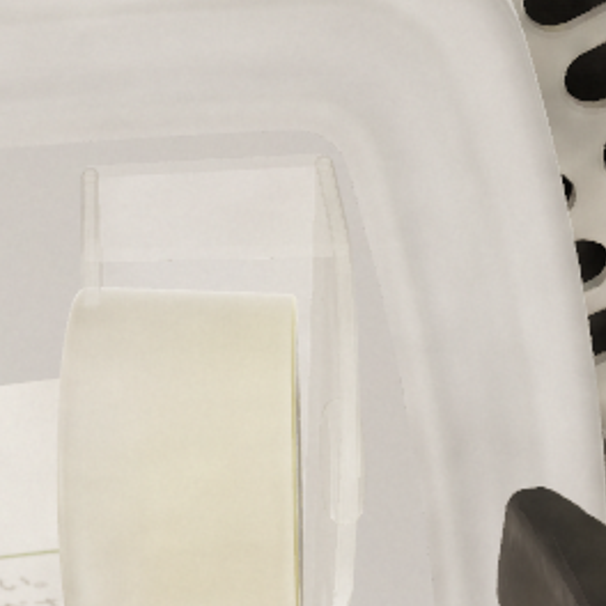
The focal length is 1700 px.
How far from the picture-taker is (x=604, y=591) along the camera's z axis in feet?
0.429

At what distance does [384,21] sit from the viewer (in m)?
0.162

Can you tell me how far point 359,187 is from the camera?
0.170 m

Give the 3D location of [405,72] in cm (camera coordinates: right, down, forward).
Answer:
(1.0, -2.2, 16.5)

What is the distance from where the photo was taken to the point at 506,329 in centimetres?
18.0

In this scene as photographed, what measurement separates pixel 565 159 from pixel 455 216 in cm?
9.4

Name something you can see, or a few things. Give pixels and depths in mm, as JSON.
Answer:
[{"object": "tape dispenser", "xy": [219, 366], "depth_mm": 147}]

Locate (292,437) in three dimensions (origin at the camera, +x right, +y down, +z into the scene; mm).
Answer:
(-1, 11, 144)

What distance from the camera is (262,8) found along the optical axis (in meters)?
0.161

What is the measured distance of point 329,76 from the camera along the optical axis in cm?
16.5

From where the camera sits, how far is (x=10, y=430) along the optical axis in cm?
18.4

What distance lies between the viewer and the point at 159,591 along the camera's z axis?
143 mm
